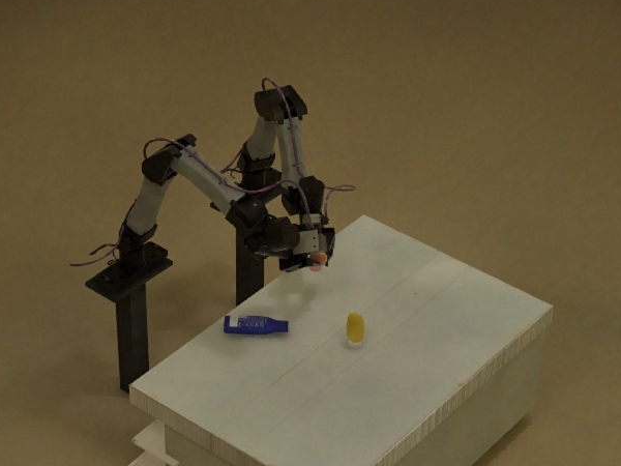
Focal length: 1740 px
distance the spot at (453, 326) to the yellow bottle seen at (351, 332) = 0.27 m
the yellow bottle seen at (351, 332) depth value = 4.15 m
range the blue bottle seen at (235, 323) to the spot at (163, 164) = 0.44 m
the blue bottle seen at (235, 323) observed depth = 4.20 m
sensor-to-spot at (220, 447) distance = 3.93 m
